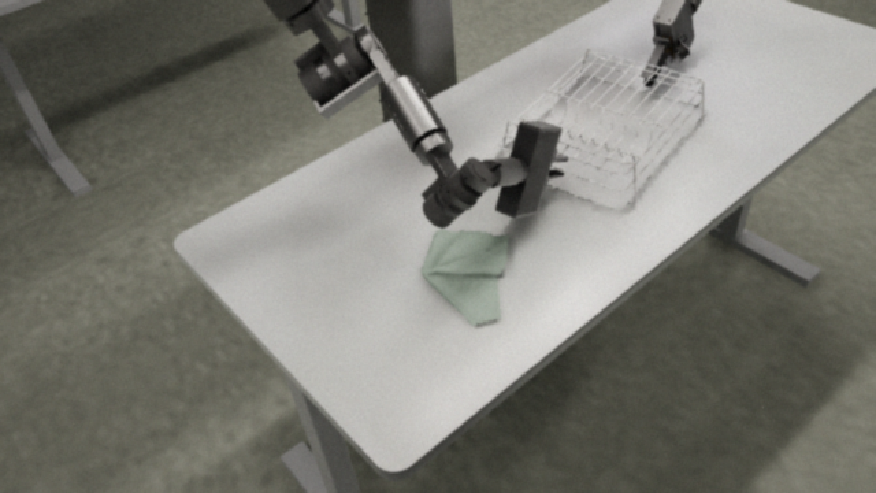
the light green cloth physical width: 0.13 m
